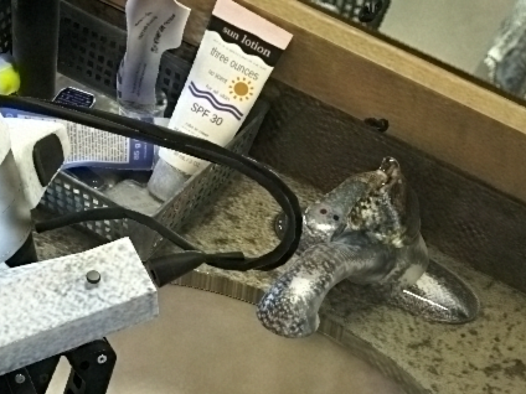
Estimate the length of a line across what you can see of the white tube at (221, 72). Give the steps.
Physical span ≈ 5.3 cm
Opposite edges: (193, 61), (261, 88)
Span in the image = √((261 − 193)² + (88 − 61)²) = 73 px
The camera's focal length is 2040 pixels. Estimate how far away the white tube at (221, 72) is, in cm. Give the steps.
Distance from the camera = focal length × physical span ÷ span in the image = 2040 × 5.3 ÷ 73 = 148.1 cm
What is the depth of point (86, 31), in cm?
154.1
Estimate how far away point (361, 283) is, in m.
1.403
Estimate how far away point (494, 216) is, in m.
1.402
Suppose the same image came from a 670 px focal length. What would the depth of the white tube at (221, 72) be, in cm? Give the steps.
Distance from the camera = focal length × physical span ÷ span in the image = 670 × 5.3 ÷ 73 = 48.6 cm
